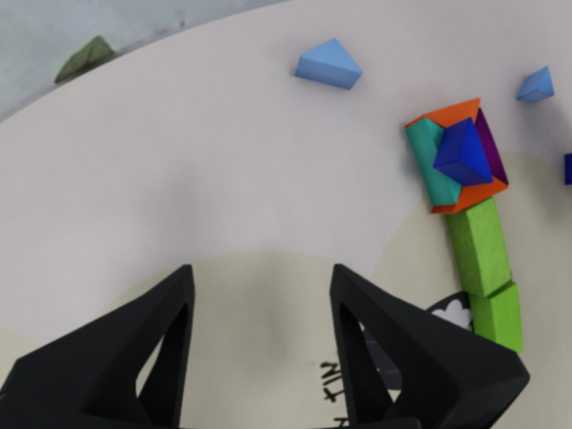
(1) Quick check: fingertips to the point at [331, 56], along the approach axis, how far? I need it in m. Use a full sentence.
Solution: In the gripper's forward direction, the gap from the tips to the point at [331, 56] measures 0.102 metres.
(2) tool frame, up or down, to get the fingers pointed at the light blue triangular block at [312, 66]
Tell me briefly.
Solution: It's up.
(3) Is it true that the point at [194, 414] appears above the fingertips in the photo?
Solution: Nope.
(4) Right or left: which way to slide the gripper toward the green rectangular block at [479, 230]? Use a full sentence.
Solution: With respect to the fingers, the green rectangular block at [479, 230] is located on the right.
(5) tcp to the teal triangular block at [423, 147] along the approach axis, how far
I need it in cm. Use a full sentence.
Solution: The gripper's remaining advance to be level with the teal triangular block at [423, 147] is 8.8 centimetres.
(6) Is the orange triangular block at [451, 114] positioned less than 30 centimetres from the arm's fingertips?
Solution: yep
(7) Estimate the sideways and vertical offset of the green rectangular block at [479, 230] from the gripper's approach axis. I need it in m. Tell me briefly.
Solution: The gripper should go 0.139 metres right and 0.012 metres down.
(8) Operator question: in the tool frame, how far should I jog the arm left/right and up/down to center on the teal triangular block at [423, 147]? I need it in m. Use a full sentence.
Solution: It's 0.104 metres right and 0.028 metres up in the gripper's frame.
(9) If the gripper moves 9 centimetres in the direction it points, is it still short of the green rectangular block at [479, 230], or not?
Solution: nope
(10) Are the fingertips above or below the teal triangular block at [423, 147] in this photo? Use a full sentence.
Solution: The fingertips appear below the teal triangular block at [423, 147] in the photo.
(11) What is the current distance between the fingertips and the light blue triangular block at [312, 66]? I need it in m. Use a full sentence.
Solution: The gap between the jaw tips and the light blue triangular block at [312, 66] is about 0.131 metres.
